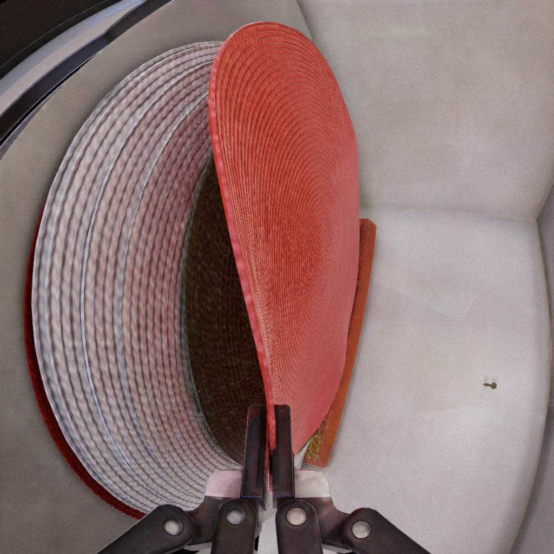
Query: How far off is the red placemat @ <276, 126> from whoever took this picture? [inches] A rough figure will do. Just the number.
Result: 6
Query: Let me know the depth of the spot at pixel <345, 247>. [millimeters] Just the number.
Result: 339
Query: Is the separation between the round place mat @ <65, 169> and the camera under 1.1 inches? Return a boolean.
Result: false
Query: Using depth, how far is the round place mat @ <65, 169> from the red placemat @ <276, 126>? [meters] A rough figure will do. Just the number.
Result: 0.11
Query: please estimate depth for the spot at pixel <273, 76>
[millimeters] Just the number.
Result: 129
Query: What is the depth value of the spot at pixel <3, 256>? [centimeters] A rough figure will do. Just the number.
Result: 6
